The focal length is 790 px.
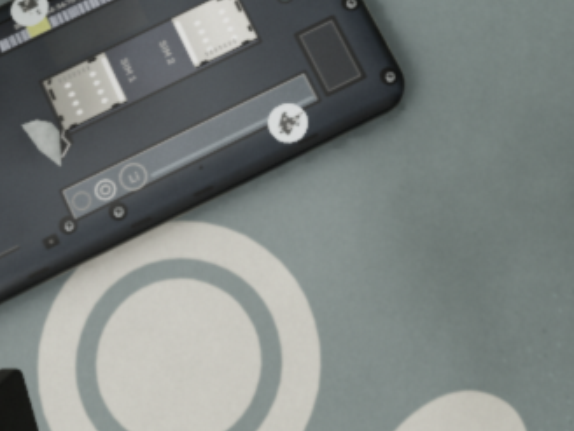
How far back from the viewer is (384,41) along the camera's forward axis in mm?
211

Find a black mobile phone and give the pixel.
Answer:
[137, 146]

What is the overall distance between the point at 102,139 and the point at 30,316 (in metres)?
0.050

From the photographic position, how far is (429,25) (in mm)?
217

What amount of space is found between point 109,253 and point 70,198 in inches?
0.69

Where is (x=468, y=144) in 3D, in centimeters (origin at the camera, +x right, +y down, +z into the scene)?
(4.9, -1.9, 21.1)

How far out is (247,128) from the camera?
0.207 metres

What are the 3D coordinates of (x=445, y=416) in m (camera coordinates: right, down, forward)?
(0.040, 0.051, 0.199)

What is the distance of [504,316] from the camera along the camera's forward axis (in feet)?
0.664

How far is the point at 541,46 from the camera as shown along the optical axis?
0.702 ft

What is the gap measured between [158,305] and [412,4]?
0.107 m

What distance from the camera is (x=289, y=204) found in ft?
0.694

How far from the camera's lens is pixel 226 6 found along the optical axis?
0.698 ft

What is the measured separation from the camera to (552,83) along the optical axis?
212 millimetres
